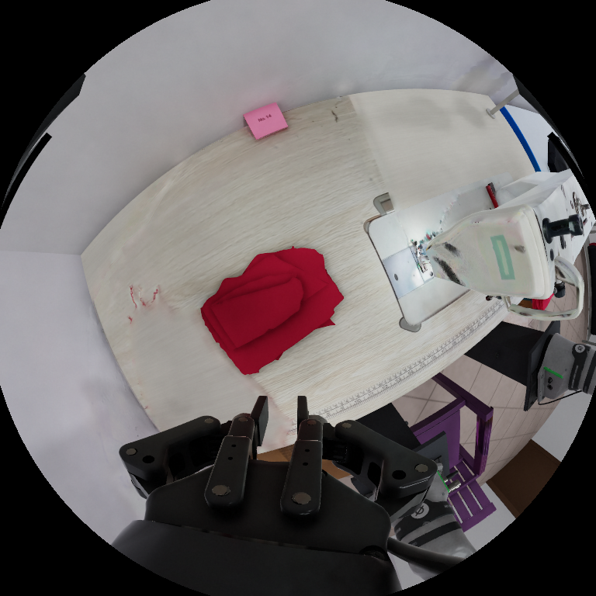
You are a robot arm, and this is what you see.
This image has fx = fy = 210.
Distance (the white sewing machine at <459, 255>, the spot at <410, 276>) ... 0.127 m
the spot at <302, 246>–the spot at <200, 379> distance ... 0.272 m
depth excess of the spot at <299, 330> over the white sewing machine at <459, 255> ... 0.128 m
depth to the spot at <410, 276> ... 0.300 m
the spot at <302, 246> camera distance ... 0.298 m
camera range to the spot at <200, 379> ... 0.317 m
